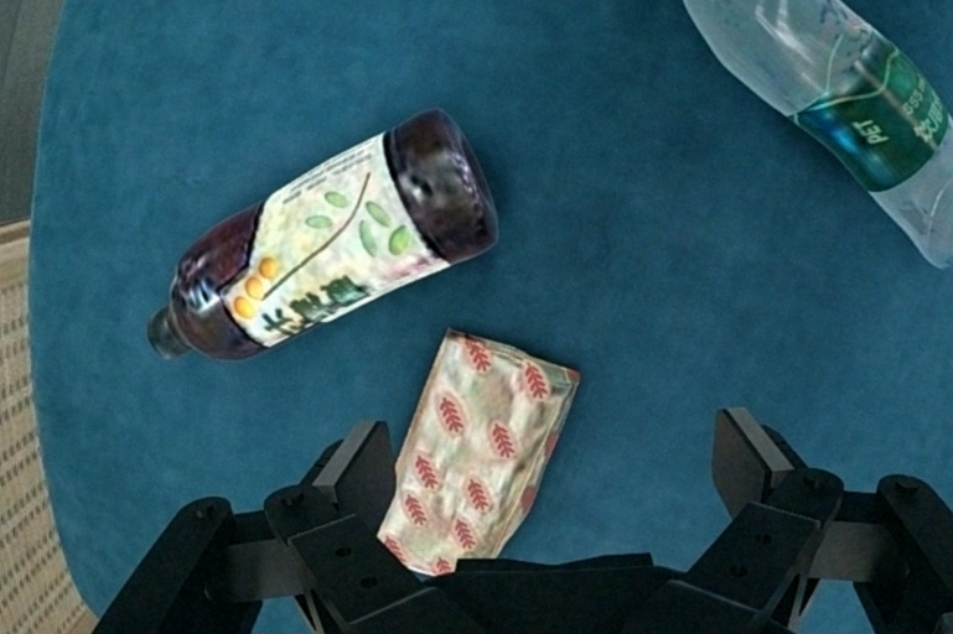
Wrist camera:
Prompt: What is the lateral distance, with direction, from the gripper tips to pixel (562, 140) (cm)?
Response: 0.6 right

Prompt: What is the lateral distance, with direction, from the gripper tips to the dark brown bottle at (270, 289) (cm)?
Response: 11.8 left

Prompt: What is the lateral distance, with direction, from the gripper tips to the clear water bottle at (871, 79) (cm)?
Response: 13.6 right

Prompt: What is the lateral distance, with direction, from the gripper tips to pixel (212, 305) (cm)?
Response: 14.9 left

Prompt: Given the gripper's current pointing direction, how far ahead of the fingertips is the dark brown bottle at (270, 289) (cm)? Just the number.
Response: 8.2

Prompt: Is it an upward or downward move in the gripper's image to point at the dark brown bottle at (270, 289)?
Response: up

